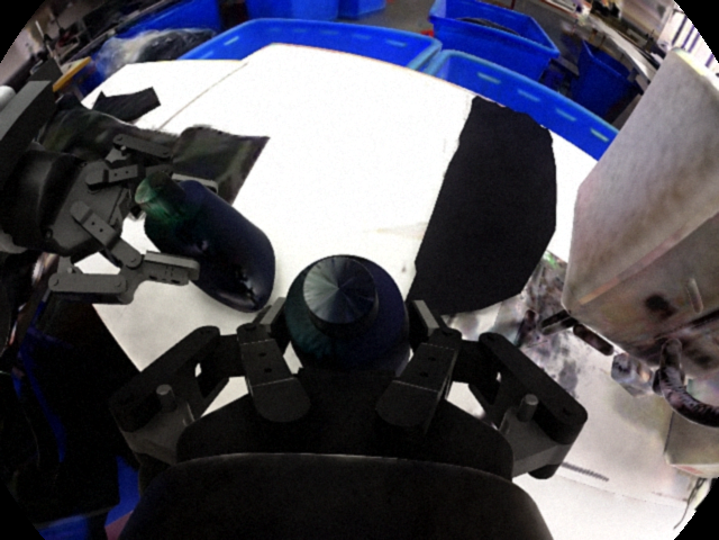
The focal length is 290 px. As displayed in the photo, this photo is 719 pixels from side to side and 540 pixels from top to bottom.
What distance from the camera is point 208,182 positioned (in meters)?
0.185

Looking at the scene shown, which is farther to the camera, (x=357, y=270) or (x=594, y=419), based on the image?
(x=594, y=419)

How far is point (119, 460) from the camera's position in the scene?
0.500m

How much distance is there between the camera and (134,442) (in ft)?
0.174

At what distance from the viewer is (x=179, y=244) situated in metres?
0.152

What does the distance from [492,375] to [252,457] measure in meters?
0.102

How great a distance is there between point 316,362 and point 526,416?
0.086 m

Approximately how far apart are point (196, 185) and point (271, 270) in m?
0.102

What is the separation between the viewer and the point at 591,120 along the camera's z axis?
69.9 cm

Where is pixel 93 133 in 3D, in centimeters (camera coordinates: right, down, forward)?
(-43.1, -22.1, 28.1)

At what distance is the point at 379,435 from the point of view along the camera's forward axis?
0.056m

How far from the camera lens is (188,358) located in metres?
0.082

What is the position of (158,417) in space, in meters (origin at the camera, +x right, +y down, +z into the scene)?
(-0.058, 0.043, 0.061)

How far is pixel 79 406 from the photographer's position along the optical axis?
18.23 inches

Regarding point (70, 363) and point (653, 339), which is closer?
point (653, 339)

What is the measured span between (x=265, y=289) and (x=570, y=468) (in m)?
0.337
